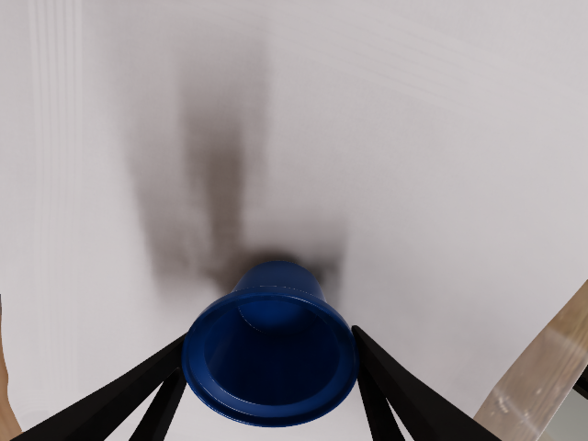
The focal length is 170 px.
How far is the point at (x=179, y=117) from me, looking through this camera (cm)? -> ~9.9 cm.
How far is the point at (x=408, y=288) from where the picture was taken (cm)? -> ~12.6 cm.
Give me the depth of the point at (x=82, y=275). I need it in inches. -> ~4.8 in.
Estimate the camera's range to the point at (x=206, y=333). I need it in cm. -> ~8.0 cm.
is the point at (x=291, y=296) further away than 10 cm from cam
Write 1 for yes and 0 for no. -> 0
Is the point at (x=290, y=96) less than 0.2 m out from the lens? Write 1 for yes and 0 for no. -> 1
